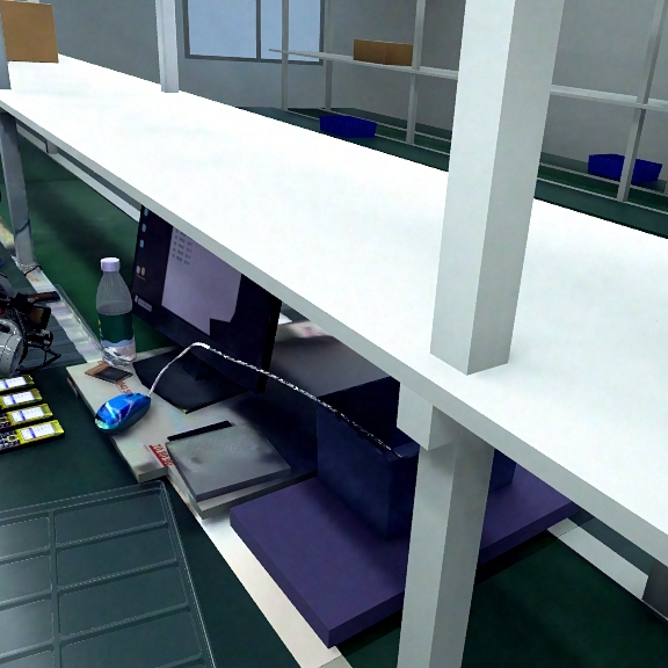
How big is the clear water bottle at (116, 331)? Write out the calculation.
Real size ≈ 21.0 cm
Edges: (111, 271), (119, 367)
Size in pixels = sqrt((119 - 111)^2 + (367 - 271)^2) = 96 px
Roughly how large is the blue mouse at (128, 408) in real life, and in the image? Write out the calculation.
Real size ≈ 11.3 cm
Edges: (96, 425), (150, 398)
Size in pixels = sqrt((150 - 96)^2 + (425 - 398)^2) = 60 px
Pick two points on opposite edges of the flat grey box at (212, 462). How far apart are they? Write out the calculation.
Real size ≈ 16.5 cm
Edges: (179, 473), (272, 445)
Size in pixels = sqrt((272 - 179)^2 + (473 - 445)^2) = 97 px
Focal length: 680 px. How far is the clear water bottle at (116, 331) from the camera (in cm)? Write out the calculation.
Depth = focal length * real size / size in pixels = 680 * 21.0 / 96 = 148.8 cm
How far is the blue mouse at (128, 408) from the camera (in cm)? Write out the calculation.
Depth = focal length * real size / size in pixels = 680 * 11.3 / 60 = 128.1 cm
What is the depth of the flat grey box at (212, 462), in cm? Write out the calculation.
Depth = focal length * real size / size in pixels = 680 * 16.5 / 97 = 115.7 cm
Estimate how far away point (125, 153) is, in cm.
118.4
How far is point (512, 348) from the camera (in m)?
0.564
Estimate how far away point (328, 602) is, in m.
0.928
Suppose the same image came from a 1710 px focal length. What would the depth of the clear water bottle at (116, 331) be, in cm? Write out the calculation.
Depth = focal length * real size / size in pixels = 1710 * 21.0 / 96 = 374.1 cm
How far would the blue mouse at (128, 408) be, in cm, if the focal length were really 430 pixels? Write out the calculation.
Depth = focal length * real size / size in pixels = 430 * 11.3 / 60 = 81.0 cm
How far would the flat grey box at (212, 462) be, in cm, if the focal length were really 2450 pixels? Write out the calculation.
Depth = focal length * real size / size in pixels = 2450 * 16.5 / 97 = 416.8 cm
